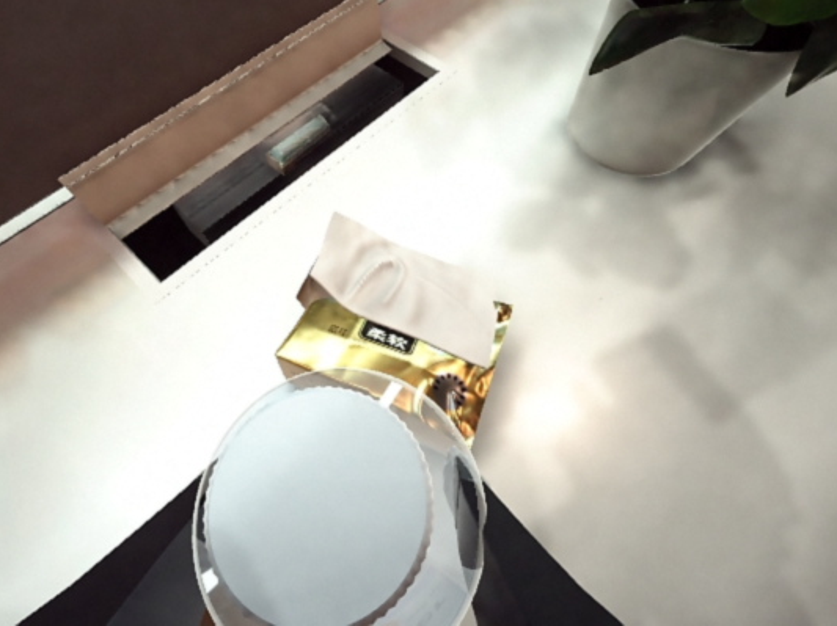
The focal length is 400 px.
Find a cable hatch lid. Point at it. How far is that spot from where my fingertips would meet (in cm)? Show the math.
Where the fingertips would meet: at (342, 466), depth ≈ 10.6 cm
Cable hatch lid: at (146, 163), depth ≈ 35.9 cm
Forward = object depth − fingertip depth = 35.9 − 10.6 = 25.3 cm
Right of the fingertips ≈ -19.1 cm
Down from the fingertips ≈ -17.4 cm
Straight-line distance = √(forward² + right² + down²) = √(25.3² + (-19.1)² + (-17.4)²) = 36.2 cm
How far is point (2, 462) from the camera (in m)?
0.28
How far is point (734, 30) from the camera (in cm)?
23.9
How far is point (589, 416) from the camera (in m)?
0.29
